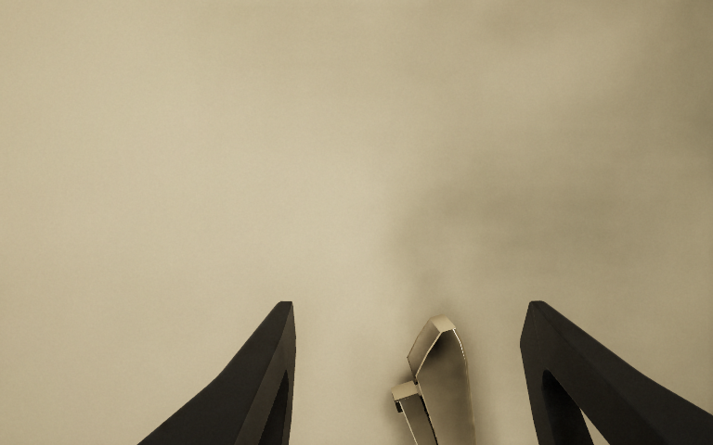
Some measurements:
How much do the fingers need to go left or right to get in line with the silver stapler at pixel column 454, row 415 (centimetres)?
Right: 1.7 centimetres.

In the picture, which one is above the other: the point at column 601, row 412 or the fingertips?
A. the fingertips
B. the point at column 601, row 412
A

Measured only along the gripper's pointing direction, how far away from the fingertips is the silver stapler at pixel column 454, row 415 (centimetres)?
1.2 centimetres.

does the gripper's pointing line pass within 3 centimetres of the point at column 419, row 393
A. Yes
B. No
B

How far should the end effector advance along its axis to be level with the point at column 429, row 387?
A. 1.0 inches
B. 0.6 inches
B

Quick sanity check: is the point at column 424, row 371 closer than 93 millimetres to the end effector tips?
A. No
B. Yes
B

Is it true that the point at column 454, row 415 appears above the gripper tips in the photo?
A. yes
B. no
B

